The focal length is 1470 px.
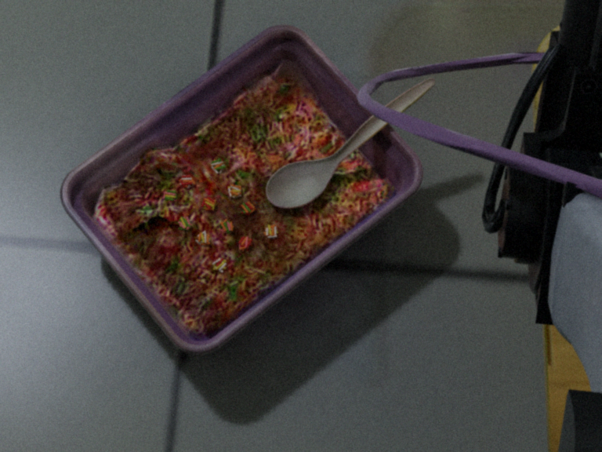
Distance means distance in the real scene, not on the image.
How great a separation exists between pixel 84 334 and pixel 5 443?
0.092 meters

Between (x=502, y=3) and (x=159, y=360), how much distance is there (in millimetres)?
377

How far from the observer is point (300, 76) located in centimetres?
104.8

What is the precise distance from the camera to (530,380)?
3.350ft

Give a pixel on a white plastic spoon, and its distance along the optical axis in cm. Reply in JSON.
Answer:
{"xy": [302, 184], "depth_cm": 102.6}

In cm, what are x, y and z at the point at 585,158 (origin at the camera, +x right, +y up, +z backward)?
(10.8, 2.5, -55.8)

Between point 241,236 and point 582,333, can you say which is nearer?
point 582,333

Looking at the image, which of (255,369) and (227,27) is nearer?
(255,369)

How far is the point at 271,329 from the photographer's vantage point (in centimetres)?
103.3

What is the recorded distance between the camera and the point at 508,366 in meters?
1.025

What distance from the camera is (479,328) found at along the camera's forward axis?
3.393 ft

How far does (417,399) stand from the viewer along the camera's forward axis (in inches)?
40.01

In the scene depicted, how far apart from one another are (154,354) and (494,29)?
35.5 cm

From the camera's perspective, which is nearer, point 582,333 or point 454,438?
point 582,333

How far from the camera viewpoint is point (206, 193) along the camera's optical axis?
1.018 m

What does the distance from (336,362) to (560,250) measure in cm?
51.5

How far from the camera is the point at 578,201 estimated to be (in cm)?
51.7

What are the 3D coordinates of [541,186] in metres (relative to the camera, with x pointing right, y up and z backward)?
(0.091, 0.015, -0.561)
